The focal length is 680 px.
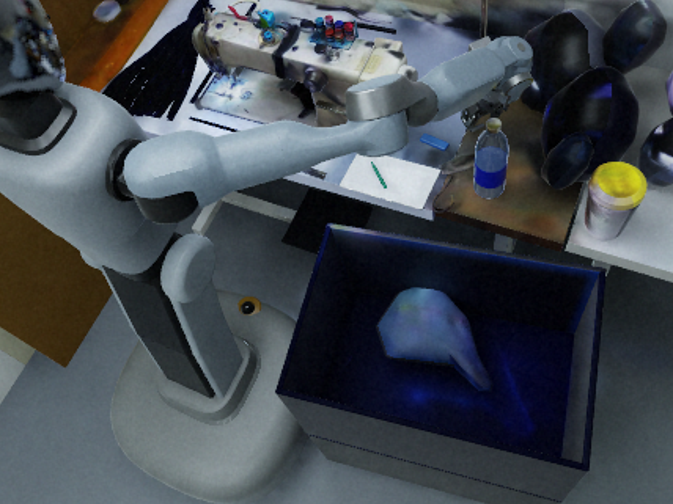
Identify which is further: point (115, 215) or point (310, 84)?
point (310, 84)

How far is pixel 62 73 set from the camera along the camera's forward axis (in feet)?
3.23

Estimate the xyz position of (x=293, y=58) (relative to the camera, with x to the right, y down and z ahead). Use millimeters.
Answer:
(-97, -434, 1491)

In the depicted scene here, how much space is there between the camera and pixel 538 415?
5.520ft

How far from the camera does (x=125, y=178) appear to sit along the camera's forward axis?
3.274 feet

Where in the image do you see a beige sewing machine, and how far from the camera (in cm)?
(257, 80), 177.5 cm

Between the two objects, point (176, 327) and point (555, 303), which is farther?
point (555, 303)

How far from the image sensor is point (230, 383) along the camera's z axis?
179.2cm

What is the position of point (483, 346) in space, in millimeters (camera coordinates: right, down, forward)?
(375, 240, 1779)

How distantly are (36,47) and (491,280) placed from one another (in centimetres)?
110.6

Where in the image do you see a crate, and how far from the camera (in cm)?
(367, 460), 183.9 cm

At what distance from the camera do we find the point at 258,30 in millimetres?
1546

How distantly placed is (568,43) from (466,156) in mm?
321

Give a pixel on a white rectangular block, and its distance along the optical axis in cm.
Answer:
(409, 190), 154.0 cm

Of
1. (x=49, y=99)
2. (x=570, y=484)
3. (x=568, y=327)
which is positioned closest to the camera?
(x=49, y=99)

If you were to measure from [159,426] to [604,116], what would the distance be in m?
1.35

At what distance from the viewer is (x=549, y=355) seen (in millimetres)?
1744

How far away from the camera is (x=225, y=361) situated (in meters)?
1.72

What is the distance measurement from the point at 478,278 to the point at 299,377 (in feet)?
1.57

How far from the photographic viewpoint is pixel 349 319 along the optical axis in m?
1.86
